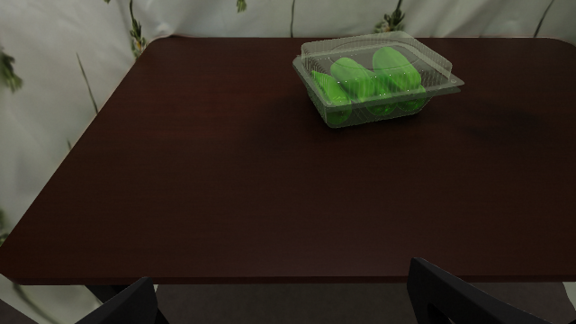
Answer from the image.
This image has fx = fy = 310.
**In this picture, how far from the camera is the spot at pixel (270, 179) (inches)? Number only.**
16.4

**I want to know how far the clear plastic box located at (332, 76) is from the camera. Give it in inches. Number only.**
16.9

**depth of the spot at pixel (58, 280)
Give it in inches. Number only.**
12.7

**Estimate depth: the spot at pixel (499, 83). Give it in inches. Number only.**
23.7

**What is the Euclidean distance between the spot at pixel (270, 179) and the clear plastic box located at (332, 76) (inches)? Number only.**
6.5

